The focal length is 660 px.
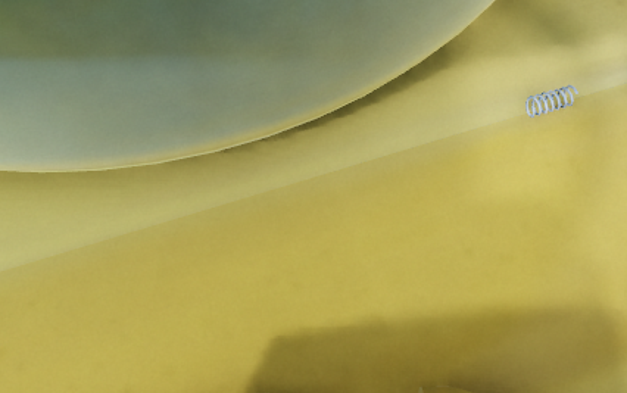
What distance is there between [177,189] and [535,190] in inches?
2.53

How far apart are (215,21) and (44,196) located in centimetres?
6.5

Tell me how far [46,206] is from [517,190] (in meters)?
0.084

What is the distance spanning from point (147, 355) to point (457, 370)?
48 mm

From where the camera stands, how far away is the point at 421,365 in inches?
4.01

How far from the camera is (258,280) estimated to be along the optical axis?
110 millimetres

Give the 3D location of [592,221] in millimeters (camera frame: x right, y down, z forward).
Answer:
(49, 4, 113)

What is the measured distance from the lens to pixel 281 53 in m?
0.082

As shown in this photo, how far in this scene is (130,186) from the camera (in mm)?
119

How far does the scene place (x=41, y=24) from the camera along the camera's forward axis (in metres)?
0.062

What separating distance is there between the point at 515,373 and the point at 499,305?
0.036ft

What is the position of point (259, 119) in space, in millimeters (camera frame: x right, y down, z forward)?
(-8, -12, 104)

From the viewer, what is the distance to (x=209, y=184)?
11.9 centimetres

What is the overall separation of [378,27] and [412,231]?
0.039m

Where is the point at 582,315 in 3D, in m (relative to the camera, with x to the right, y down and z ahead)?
(0.043, 0.019, 0.105)

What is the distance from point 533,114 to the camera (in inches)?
4.77

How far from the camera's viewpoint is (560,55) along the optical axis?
13.2 cm

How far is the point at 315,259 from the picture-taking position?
11.1cm
